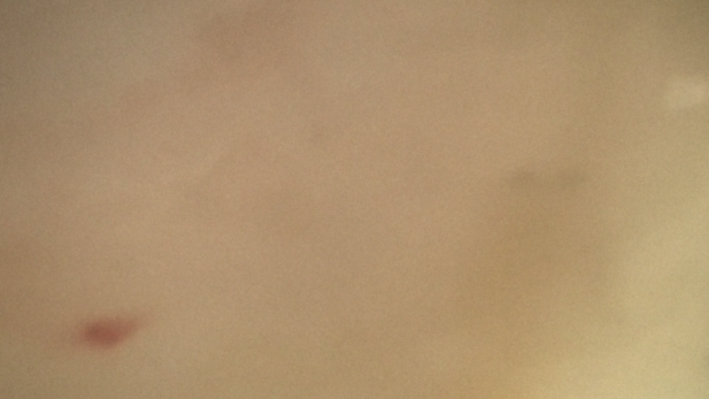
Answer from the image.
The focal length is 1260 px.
Query: Give me the difference in range between the surface at x=146, y=327 and the surface at x=415, y=18, the first being farther. (Unit: inches) Leave out the unit.
Result: 1.8
Query: Can you estimate how far the surface at x=129, y=298 is from the surface at x=355, y=9? (Unit: inches) Leave out the unit.
Result: 3.3
Query: From the camera, how far is the surface at x=355, y=9? (Unit: inches) Leave out the unit.
Result: 9.1
